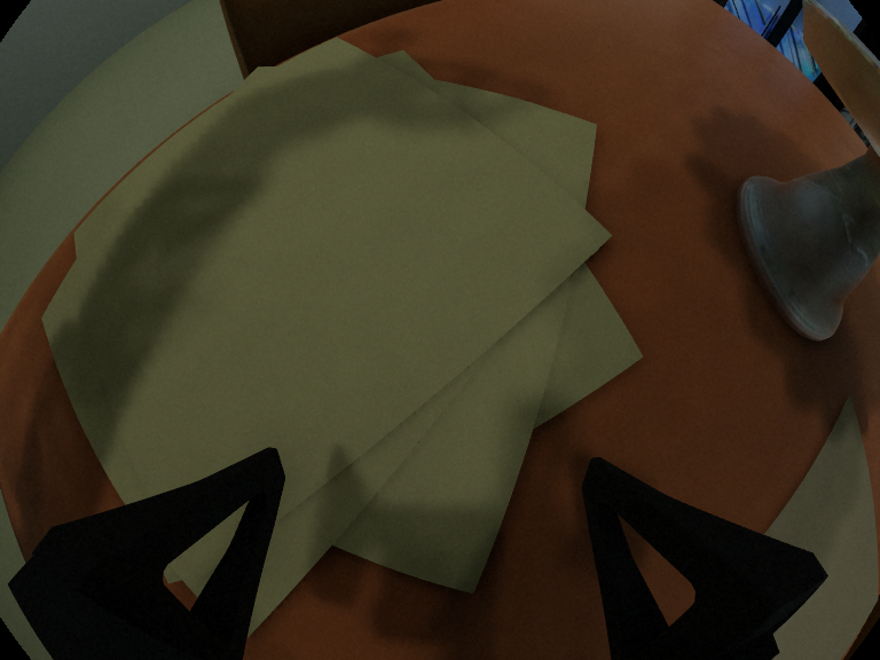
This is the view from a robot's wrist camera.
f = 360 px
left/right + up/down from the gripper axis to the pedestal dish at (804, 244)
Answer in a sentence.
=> Along its own axes, the gripper should go toward the pedestal dish by 23.7 cm right and 7.8 cm up.
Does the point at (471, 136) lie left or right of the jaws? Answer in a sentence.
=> With the gripper as reference, the point at (471, 136) sits to the right.
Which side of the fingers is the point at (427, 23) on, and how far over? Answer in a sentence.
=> The lateral move that lines the hand up with the point at (427, 23) is 1.3 cm left.
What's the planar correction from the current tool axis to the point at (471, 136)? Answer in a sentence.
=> To line the gripper up with the point at (471, 136) in its own frame, it should move 1.9 cm right and 11.5 cm up.
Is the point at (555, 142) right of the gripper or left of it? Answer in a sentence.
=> To center on the point at (555, 142), the arm must translate right.
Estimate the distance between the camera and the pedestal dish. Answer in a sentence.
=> From where the picture was taken, the pedestal dish is about 14.4 cm away.
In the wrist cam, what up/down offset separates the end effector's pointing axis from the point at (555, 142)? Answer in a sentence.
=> The vertical component of the point at (555, 142)'s offset from the gripper axis, in the wrist image, is 11.5 cm up.
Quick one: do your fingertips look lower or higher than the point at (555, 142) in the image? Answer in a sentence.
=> In the image, the fingertips appear lower than the point at (555, 142).
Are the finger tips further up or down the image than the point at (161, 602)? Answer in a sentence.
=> The finger tips are further up in the image.
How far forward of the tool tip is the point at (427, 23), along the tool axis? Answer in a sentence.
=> Only counting the approach direction, the point at (427, 23) is forward of the fingertip plane by 25.4 cm.
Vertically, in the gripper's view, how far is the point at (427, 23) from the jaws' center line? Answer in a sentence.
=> Looking through the wrist camera, the vertical separation between the gripper's forward line and the point at (427, 23) is 24.8 cm up.
